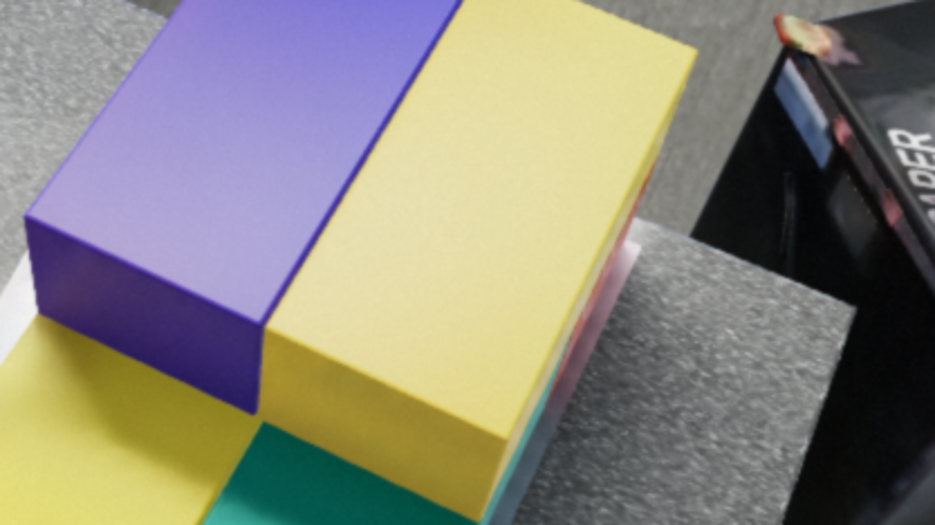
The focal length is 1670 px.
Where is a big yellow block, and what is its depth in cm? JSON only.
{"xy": [507, 142], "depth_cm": 61.1}
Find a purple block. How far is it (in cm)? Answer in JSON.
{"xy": [285, 1], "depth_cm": 64.0}
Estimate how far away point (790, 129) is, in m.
1.32
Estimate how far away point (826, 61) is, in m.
1.27
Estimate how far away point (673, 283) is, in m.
0.74
